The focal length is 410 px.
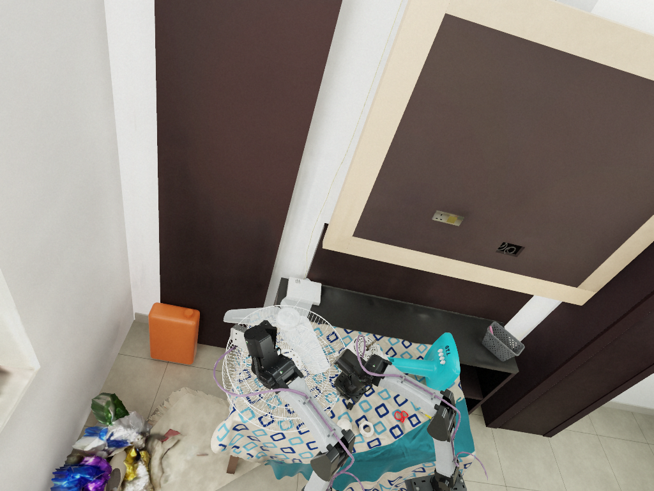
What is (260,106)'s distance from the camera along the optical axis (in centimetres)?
138.0

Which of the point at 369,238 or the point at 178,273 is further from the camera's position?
the point at 178,273

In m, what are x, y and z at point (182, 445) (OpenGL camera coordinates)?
(-0.717, -0.989, -2.033)

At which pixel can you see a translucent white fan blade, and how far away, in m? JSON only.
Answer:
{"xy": [296, 314], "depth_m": 1.306}

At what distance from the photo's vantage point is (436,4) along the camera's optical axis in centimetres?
115.1

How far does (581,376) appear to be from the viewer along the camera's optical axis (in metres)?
2.131

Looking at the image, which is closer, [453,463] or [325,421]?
[325,421]

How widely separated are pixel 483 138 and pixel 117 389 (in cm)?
212.0

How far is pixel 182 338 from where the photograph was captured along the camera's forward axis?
2.154 meters

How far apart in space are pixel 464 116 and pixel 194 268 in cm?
133.5

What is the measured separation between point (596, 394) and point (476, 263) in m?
1.169

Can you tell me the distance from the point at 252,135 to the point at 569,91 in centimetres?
105.0

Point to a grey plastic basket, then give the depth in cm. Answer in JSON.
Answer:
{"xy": [501, 354], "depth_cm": 206.7}

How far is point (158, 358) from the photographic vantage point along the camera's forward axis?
230.2 centimetres

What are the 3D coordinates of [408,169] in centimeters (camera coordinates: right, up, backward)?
(30.2, 28.1, -152.2)

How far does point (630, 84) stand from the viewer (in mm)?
1282

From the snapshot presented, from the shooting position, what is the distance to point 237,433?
1496 mm

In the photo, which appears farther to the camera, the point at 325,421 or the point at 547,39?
the point at 547,39

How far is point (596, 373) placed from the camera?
2.105 metres
